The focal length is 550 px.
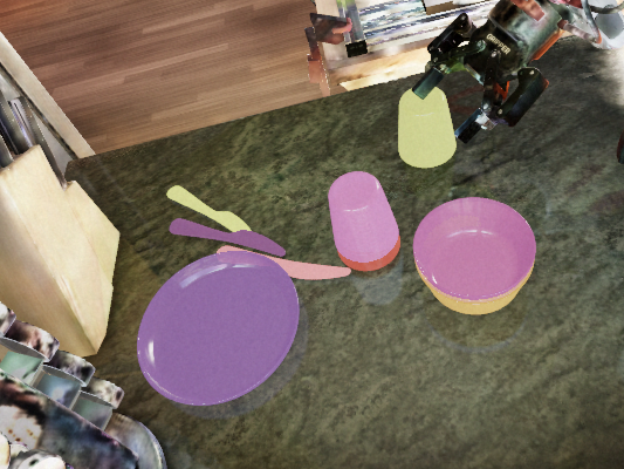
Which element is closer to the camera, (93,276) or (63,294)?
(63,294)

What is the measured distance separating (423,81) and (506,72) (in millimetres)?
103

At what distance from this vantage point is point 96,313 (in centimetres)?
65.7

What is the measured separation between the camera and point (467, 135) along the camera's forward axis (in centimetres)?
59.7

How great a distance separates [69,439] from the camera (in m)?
0.46

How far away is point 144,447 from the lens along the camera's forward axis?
0.56 meters

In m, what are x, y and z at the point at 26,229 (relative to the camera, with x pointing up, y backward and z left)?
(0.006, -0.564, 0.284)

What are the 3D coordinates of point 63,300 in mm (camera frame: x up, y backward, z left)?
(-70, -606, 264)

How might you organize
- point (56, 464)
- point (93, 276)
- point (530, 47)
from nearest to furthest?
point (56, 464) < point (530, 47) < point (93, 276)

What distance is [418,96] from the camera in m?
0.66

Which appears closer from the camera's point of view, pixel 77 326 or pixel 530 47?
pixel 530 47

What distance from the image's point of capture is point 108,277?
70.6cm

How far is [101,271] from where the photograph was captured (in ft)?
2.25

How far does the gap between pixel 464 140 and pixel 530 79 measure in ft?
0.30

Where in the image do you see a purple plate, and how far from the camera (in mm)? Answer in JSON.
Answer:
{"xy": [218, 352], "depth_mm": 621}

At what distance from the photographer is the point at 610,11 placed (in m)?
0.43

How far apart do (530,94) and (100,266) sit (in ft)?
1.75

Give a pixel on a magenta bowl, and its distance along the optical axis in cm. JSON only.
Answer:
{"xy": [499, 246], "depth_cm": 59.3}

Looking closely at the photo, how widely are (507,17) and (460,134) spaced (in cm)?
12.7
